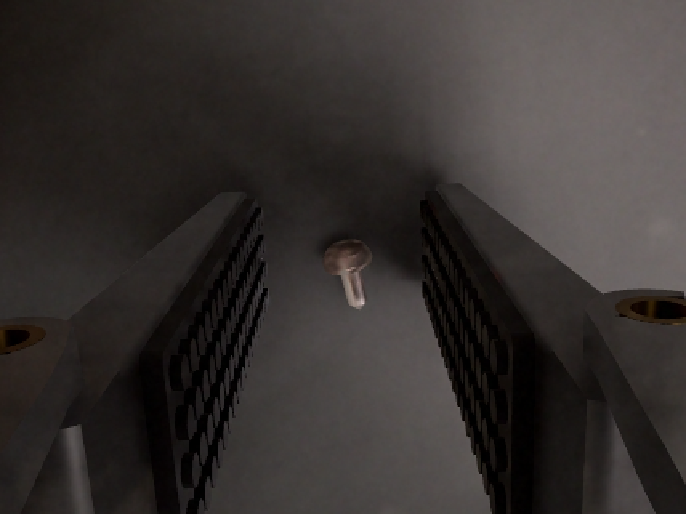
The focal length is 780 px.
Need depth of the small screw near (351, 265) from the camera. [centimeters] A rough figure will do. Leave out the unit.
14
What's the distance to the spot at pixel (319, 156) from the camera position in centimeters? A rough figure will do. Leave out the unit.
14
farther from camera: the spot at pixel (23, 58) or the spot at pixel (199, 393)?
spot at pixel (23, 58)
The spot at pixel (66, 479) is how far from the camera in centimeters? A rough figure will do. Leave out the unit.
5
